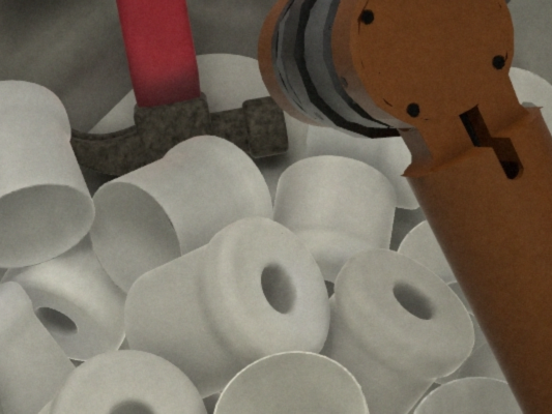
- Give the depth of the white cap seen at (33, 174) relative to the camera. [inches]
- Approximately 26.0 inches
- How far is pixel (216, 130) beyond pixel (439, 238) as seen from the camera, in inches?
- Approximately 12.3 inches
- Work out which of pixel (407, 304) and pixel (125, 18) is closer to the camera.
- Pixel (407, 304)
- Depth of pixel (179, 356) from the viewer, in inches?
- Approximately 24.5 inches
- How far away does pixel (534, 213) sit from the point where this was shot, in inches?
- Approximately 17.4 inches
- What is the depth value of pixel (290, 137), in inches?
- Approximately 31.4 inches
